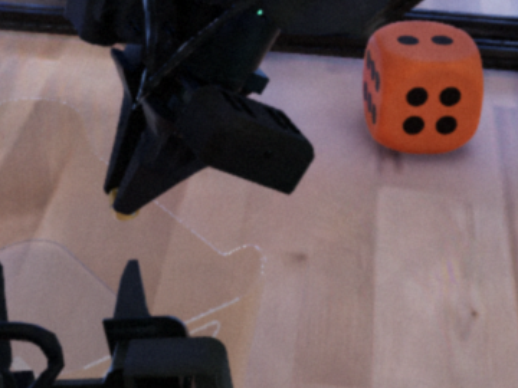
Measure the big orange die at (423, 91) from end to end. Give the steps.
Real size ≈ 10.7 cm
Edges: (423, 21), (423, 153)
Size in the image = 153 − 21 = 132 px
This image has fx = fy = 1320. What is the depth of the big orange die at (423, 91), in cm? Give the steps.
Depth = focal length × real size ÷ size in the image = 1320 × 10.7 ÷ 132 = 107.0 cm
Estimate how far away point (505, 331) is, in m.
0.83
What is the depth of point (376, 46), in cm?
101.9
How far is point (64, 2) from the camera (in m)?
1.24
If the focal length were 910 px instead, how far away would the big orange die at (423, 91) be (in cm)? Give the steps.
Depth = focal length × real size ÷ size in the image = 910 × 10.7 ÷ 132 = 73.8 cm
